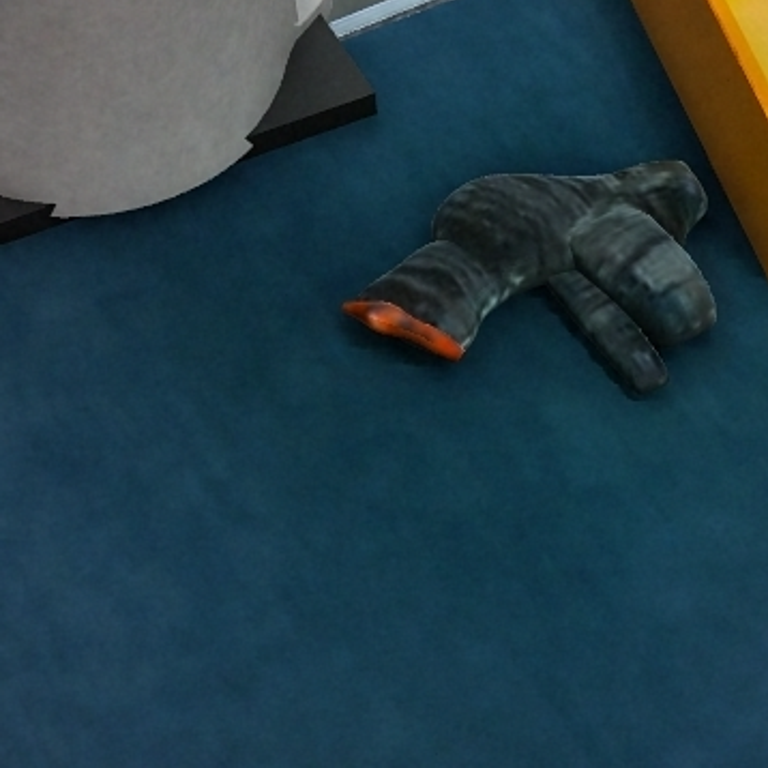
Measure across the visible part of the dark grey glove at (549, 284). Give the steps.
Actual size ~ 11.5 cm
Endpoints: (356, 300), (700, 273)
Size in the image = sqrt((700 - 356)**2 + (300 - 273)**2) = 345 px
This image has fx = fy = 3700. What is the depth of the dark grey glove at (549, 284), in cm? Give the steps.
Distance = focal length * actual size / size in the image = 3700 * 11.5 / 345 = 123.3 cm
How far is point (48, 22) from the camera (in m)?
1.222
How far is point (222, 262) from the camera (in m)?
1.261
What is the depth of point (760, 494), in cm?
118.7
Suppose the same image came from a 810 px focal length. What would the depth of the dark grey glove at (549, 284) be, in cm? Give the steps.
Distance = focal length * actual size / size in the image = 810 * 11.5 / 345 = 27.0 cm
